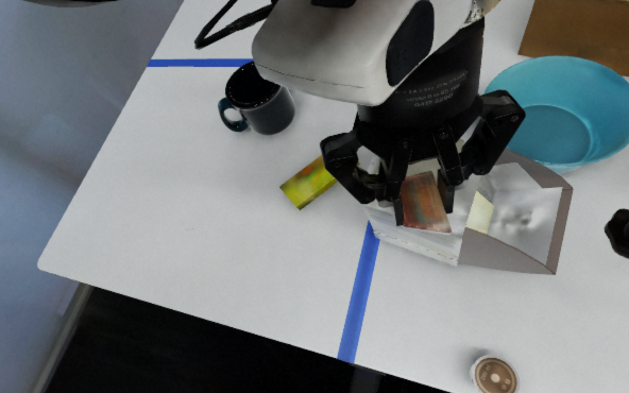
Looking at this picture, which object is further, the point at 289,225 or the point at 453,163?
the point at 289,225

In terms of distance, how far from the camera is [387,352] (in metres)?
0.47

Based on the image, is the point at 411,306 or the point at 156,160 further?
the point at 156,160

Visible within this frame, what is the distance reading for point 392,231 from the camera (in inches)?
18.55

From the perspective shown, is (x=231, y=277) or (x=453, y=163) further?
(x=231, y=277)

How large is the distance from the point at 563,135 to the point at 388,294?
342mm

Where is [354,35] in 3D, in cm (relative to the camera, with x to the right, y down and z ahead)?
(1.4, -5.8, 13.0)

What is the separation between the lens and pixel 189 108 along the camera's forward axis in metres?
0.76

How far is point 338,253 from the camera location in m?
0.54

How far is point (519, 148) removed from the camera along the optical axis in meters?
0.53

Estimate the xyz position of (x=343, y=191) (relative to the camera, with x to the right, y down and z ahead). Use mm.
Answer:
(47, -8, 582)

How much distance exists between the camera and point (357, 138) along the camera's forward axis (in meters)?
0.24

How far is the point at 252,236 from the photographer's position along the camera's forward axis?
593 mm

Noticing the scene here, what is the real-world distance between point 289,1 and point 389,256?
16.44 inches

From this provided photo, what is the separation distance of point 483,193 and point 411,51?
0.41 metres

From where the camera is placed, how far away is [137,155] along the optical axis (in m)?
0.75

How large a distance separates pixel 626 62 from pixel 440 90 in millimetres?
522

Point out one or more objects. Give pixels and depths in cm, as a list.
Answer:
- small brown block (421,217): 31.2 cm
- dark mug (273,109): 61.4 cm
- yellow block (312,174): 59.6 cm
- small white cup (483,372): 39.3 cm
